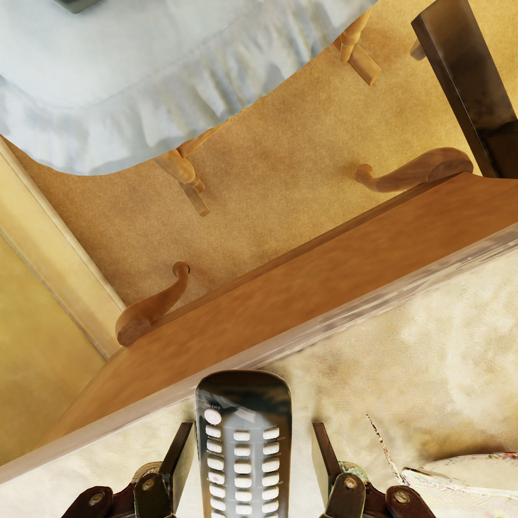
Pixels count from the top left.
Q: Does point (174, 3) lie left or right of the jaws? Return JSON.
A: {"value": "left"}
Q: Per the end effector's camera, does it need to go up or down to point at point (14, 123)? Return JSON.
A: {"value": "up"}
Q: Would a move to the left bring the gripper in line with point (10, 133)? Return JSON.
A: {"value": true}
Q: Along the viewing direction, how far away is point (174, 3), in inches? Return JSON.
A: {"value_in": 7.1}
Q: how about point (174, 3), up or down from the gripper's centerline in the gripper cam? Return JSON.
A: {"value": "up"}
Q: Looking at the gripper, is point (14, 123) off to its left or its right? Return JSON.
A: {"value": "left"}
